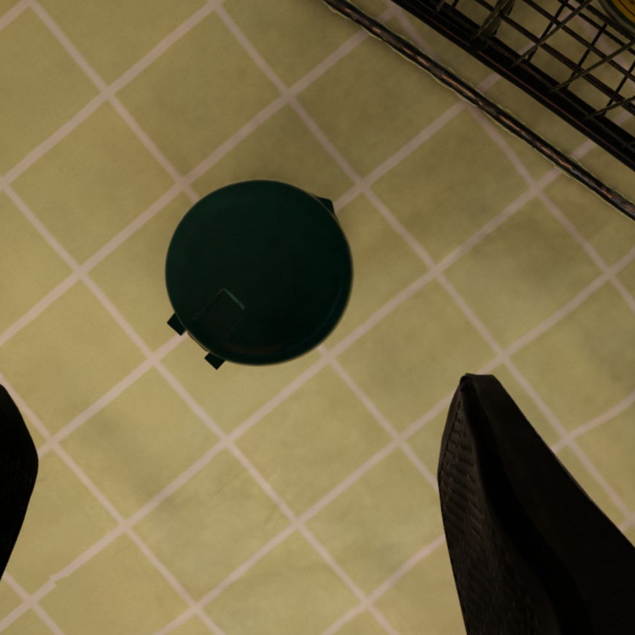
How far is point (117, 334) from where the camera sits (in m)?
0.21

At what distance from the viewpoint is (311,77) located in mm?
211

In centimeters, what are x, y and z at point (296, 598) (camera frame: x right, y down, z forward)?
(-0.8, 10.3, 22.2)

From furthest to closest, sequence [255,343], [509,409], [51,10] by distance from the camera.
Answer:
[51,10]
[255,343]
[509,409]

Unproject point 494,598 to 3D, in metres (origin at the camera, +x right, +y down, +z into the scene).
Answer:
(0.020, 0.032, 0.070)

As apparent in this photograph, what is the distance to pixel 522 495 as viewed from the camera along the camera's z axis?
67mm

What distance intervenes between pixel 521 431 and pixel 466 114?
6.46 inches

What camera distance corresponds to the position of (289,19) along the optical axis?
0.21 metres

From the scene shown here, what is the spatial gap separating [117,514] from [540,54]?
0.716ft

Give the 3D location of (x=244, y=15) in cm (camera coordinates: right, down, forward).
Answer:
(-2.5, -10.2, 21.0)

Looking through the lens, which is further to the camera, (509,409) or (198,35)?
(198,35)

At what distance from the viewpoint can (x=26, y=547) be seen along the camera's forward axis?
8.64 inches

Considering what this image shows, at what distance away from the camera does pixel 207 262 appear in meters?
0.12

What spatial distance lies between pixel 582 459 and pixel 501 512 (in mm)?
178

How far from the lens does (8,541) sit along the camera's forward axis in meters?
0.09

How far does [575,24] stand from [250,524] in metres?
0.21

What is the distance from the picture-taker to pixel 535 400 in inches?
8.69

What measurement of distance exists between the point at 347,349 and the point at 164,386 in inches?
2.61

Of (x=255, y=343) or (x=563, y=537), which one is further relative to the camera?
(x=255, y=343)

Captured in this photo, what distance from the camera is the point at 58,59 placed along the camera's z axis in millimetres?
209

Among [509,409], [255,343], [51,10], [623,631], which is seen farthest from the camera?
[51,10]

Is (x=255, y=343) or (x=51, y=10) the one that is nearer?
(x=255, y=343)

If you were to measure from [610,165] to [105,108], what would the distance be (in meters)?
0.18
